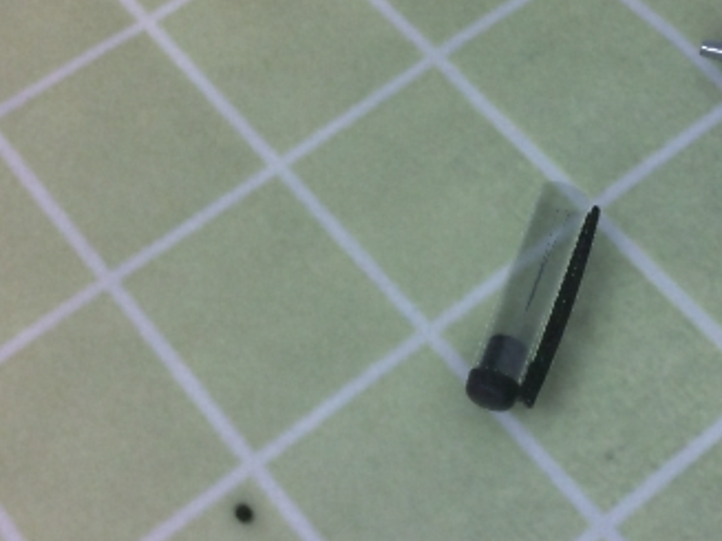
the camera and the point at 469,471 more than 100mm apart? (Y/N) Y
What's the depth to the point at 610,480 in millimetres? 219mm
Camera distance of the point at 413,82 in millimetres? 262mm
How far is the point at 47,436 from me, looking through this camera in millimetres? 235mm
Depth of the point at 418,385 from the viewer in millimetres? 231mm
